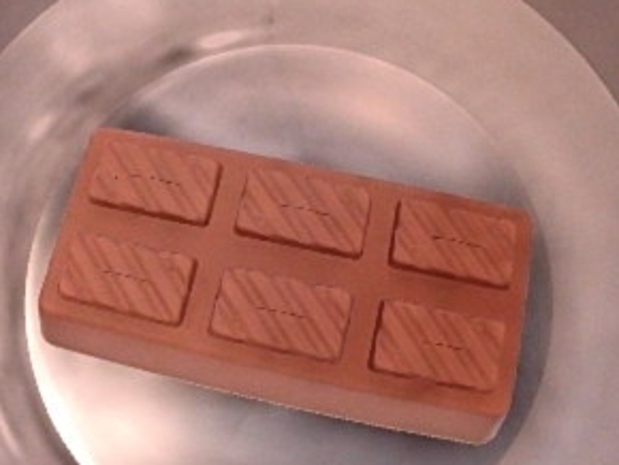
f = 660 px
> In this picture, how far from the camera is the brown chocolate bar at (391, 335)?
81 mm
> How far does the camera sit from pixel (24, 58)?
89 mm
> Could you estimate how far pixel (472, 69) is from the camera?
105 mm
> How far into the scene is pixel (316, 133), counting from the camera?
104 mm
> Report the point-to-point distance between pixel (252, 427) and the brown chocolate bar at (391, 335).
25 mm
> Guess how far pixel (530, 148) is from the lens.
103 mm
